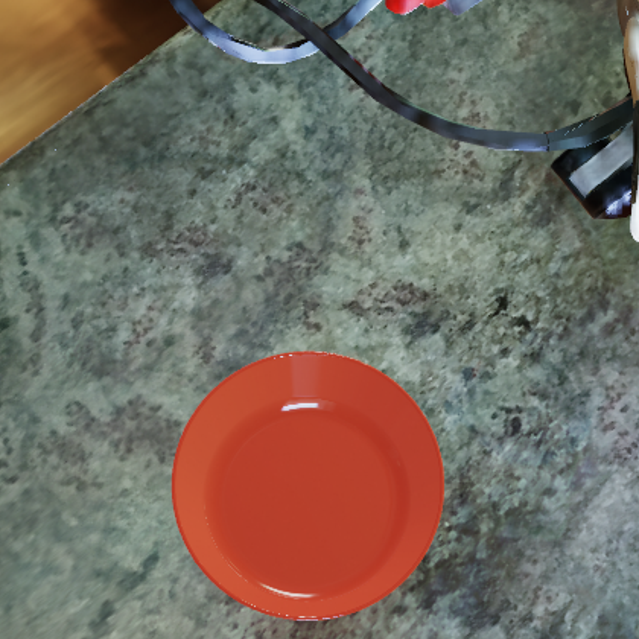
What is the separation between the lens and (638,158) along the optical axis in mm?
576

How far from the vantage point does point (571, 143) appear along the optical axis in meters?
0.608

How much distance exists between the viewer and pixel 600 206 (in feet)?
2.242

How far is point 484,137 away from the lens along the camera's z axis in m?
0.603

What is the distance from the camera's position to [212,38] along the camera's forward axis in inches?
24.28

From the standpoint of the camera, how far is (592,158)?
2.246 ft

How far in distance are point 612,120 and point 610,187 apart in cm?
7.4

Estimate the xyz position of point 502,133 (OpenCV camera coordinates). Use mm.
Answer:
(60, -61, 604)

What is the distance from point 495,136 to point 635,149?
0.148 ft

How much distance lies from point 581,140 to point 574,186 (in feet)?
0.279

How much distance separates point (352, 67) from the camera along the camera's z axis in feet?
1.992

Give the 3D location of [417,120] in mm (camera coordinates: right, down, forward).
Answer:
(32, -64, 603)

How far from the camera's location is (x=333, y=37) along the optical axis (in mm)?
629
